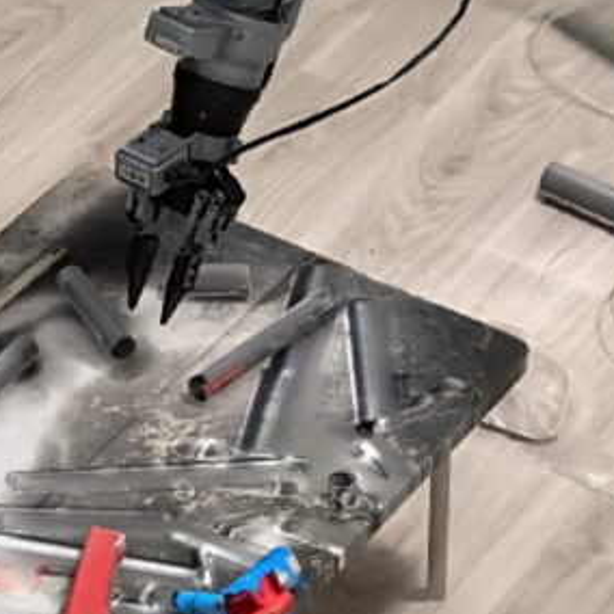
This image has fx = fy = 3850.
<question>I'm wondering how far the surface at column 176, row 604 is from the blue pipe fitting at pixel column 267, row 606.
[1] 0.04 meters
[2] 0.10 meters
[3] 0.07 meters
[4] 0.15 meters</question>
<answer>3</answer>
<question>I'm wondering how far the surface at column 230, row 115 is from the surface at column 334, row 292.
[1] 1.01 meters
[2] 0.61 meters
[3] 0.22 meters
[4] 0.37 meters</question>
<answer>3</answer>
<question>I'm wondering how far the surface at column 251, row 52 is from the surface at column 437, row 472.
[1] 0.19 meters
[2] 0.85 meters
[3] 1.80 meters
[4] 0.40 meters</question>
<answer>4</answer>
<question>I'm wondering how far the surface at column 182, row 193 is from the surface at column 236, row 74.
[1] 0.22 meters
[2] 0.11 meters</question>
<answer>2</answer>
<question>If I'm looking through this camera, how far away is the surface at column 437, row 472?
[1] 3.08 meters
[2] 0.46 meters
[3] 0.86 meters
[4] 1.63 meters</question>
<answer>1</answer>
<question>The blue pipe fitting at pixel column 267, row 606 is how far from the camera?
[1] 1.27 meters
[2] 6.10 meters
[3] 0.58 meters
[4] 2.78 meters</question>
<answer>4</answer>
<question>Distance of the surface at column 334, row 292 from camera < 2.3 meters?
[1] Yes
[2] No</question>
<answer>2</answer>
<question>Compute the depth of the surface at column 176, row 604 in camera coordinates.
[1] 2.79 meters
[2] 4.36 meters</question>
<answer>1</answer>
